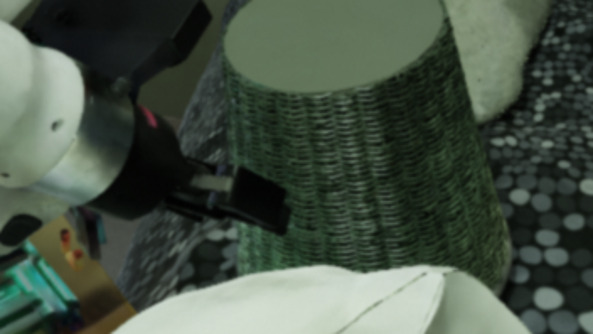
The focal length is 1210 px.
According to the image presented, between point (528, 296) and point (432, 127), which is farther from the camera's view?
point (528, 296)

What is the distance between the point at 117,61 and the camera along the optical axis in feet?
2.450

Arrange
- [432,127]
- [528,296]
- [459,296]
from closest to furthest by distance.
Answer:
[459,296] < [432,127] < [528,296]

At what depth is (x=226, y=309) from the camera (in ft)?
2.014

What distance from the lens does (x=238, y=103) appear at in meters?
1.041

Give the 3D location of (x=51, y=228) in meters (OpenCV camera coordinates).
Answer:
(-0.256, 0.065, 1.248)

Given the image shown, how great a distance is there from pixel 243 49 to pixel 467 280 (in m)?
0.513

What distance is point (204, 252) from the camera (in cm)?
126.1

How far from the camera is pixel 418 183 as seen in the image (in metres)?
1.024

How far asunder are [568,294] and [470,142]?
197 mm

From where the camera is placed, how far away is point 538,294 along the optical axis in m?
1.170

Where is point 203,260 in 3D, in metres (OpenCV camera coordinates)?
(-0.097, 0.097, 1.254)

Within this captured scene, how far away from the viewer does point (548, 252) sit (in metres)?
1.202

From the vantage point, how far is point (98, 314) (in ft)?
3.793

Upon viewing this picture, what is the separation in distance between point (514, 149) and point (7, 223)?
70.4 cm

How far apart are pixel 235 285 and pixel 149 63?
16.7 centimetres

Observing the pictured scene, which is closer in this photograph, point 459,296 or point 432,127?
point 459,296

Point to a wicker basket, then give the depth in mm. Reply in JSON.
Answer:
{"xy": [275, 53], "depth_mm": 1023}
